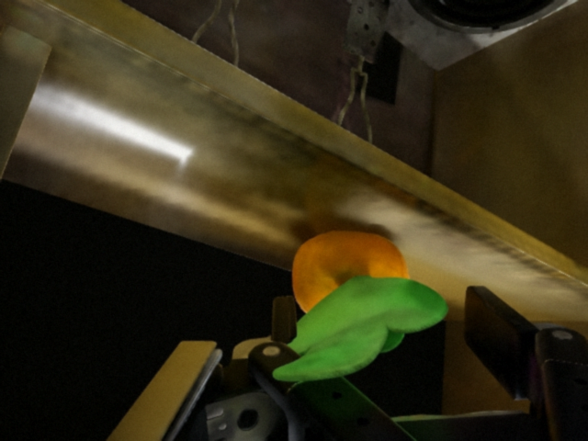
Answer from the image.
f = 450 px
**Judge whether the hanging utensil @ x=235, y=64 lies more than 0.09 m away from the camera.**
yep

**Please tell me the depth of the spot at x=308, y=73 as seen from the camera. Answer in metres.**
0.342 m, roughly.

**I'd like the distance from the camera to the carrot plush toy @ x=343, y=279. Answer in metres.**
0.157 m, roughly.

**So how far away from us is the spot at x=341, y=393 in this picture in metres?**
Roughly 0.090 m from the viewpoint.

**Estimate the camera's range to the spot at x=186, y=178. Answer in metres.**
The depth is 0.157 m.

